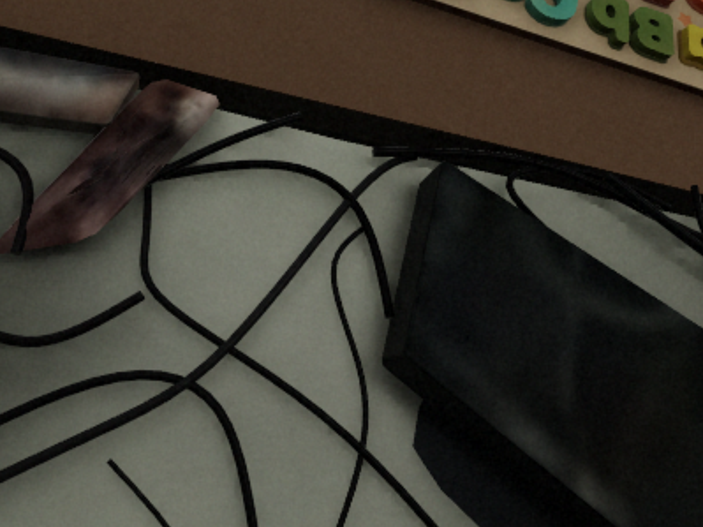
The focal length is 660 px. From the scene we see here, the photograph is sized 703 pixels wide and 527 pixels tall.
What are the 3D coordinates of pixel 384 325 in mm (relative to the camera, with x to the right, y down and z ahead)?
(15, 30, 332)

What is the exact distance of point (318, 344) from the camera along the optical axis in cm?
31.8

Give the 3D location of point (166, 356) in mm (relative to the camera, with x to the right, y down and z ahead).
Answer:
(-84, 42, 292)

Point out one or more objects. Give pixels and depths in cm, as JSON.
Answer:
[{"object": "long grey cylinder", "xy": [74, 90], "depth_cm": 30.0}]

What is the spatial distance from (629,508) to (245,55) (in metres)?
0.281

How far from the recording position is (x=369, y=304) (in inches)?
13.08

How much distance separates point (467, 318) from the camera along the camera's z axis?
31.3 cm

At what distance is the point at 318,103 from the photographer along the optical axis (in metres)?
0.350

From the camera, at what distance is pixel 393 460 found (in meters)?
0.313

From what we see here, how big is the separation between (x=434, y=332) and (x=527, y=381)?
4.8 centimetres

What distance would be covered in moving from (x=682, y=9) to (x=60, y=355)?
0.435 meters

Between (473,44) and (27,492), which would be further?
(473,44)

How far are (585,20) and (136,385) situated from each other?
1.123 feet

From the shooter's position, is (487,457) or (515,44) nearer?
(487,457)

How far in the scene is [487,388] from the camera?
1.002ft

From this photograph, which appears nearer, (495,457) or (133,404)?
(133,404)

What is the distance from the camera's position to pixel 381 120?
36.6 cm

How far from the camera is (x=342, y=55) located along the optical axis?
363 mm
